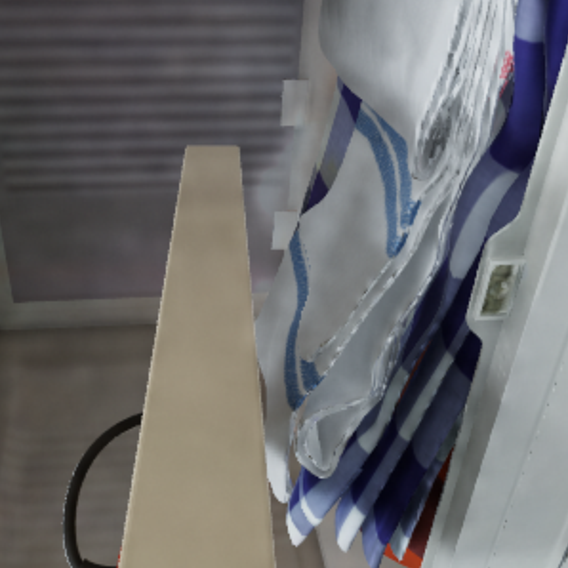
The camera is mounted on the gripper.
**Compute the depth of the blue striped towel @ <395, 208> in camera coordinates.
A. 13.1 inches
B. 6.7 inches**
A

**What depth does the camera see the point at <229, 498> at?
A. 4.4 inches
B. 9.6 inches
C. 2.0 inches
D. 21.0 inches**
A

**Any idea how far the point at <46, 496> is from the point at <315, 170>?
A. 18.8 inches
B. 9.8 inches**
B

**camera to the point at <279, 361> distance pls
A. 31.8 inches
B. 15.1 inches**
B

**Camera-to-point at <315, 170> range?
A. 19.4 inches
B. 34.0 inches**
A

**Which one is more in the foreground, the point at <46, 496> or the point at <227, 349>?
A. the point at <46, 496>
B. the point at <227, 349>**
B

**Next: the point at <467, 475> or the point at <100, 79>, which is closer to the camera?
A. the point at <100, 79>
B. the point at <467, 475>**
B

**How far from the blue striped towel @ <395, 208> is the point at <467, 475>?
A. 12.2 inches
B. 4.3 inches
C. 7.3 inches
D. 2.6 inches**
B

